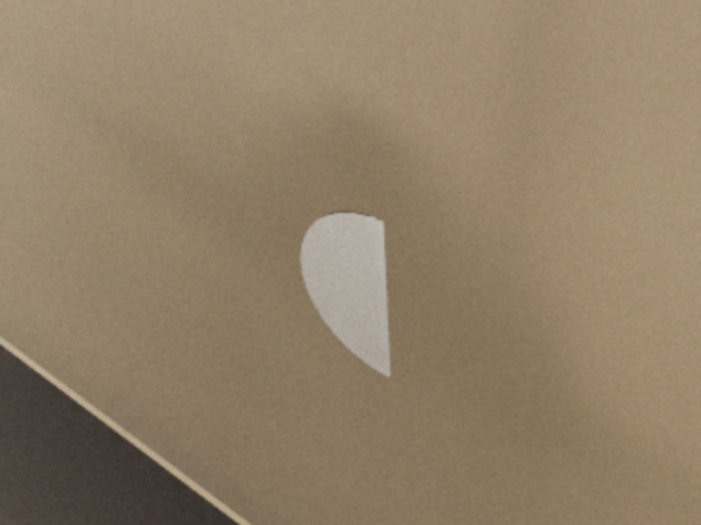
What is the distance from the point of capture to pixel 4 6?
0.602 ft

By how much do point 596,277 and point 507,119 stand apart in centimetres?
1.6

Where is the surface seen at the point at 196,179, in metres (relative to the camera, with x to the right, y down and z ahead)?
(-0.017, -0.009, 0.176)

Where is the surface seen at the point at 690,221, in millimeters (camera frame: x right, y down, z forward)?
(27, -3, 128)

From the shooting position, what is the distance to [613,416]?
149 millimetres

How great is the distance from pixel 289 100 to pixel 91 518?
11.7 centimetres

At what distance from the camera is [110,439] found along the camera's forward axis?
0.755 ft

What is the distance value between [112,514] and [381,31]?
12.7 cm

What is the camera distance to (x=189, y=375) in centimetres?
20.4

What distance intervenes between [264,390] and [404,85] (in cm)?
6.0

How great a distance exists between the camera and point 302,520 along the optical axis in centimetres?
20.5

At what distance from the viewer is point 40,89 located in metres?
0.189

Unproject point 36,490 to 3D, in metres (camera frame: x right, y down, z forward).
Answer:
(-0.051, 0.037, 0.262)

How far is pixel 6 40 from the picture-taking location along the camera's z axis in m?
0.188

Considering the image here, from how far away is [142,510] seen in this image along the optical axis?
0.237 metres

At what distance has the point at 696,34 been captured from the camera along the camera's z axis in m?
0.117
